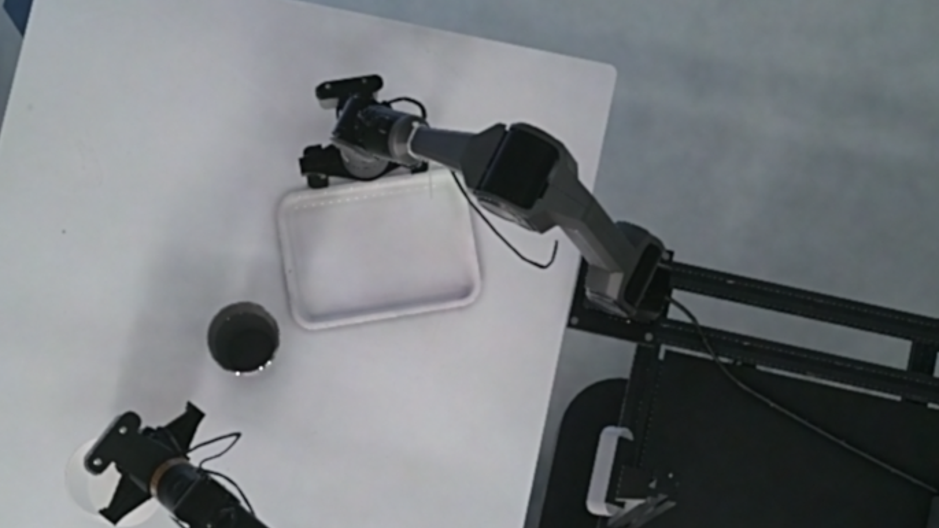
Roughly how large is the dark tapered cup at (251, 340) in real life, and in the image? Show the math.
Actual span ≈ 8.8 cm
Opposite edges: (208, 326), (278, 349)
Span in the image = √((278 - 208)² + (349 - 326)²) = 74 px
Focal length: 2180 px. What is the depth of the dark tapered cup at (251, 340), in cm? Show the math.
Depth = focal length × actual span / span in the image = 2180 × 8.8 / 74 = 259.2 cm
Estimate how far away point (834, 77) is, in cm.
353.2
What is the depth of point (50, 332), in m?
2.73
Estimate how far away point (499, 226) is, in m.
2.74
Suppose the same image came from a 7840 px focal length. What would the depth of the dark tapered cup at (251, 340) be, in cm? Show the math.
Depth = focal length × actual span / span in the image = 7840 × 8.8 / 74 = 932.3 cm
